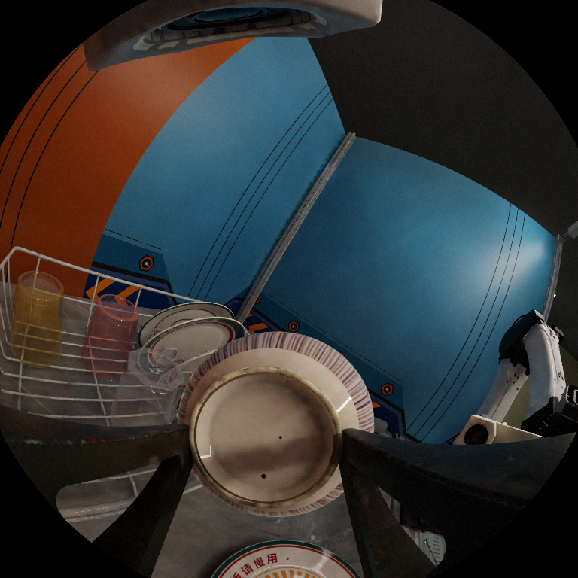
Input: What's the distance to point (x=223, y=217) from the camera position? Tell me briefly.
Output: The range from the camera to point (x=223, y=217) is 59.8 cm.
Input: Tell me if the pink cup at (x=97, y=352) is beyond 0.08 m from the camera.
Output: yep
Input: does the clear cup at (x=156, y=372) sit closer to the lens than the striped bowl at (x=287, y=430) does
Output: nope
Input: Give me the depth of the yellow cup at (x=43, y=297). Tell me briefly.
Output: The yellow cup at (x=43, y=297) appears at a camera distance of 12.7 cm.
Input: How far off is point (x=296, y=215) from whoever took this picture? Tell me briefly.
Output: From the lens, point (x=296, y=215) is about 82.2 cm away.
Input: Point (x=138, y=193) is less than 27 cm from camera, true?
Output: nope
